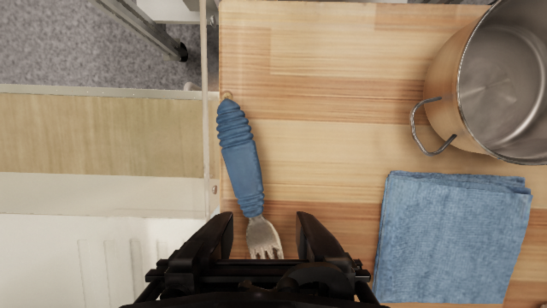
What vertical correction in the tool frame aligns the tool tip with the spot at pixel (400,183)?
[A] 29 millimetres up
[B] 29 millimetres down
[A]
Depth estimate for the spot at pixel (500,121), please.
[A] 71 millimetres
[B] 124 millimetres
[B]
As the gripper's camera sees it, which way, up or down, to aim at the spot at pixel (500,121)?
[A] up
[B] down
[A]
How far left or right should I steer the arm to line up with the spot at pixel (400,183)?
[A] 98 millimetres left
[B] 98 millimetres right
[B]
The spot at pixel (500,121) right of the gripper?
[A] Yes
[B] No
[A]
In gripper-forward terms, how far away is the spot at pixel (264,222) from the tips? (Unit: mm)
5 millimetres
